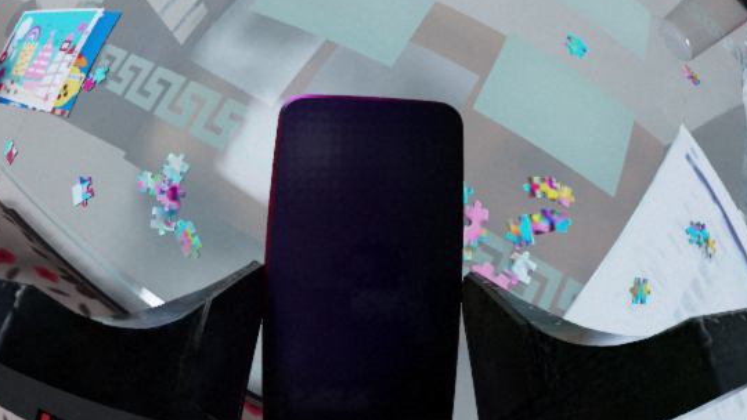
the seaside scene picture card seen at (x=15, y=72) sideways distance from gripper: 356 millimetres left.
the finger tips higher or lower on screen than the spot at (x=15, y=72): Lower.
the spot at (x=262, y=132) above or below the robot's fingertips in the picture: Above.
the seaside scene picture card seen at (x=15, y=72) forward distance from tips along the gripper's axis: 170 millimetres.
